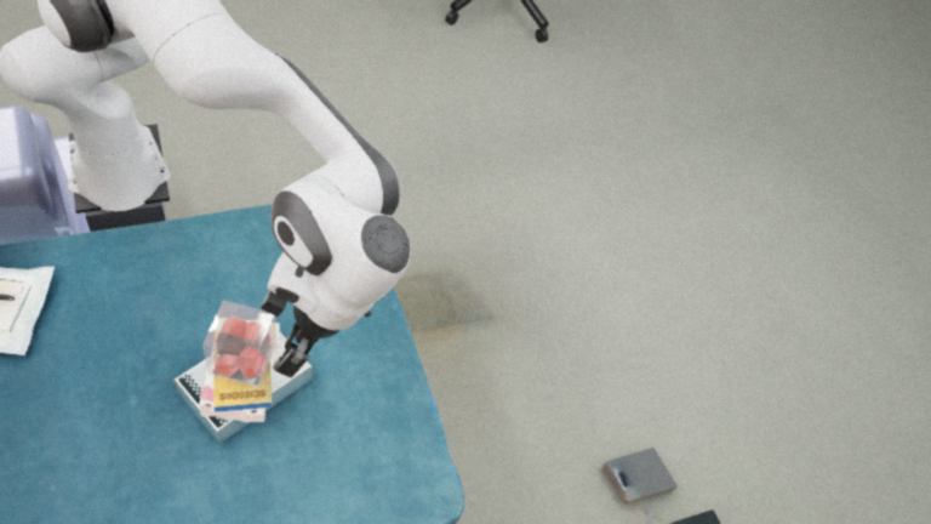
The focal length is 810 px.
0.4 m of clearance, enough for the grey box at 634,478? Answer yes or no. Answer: yes
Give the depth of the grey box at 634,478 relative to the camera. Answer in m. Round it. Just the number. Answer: 2.2
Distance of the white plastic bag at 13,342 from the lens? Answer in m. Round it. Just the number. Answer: 1.3
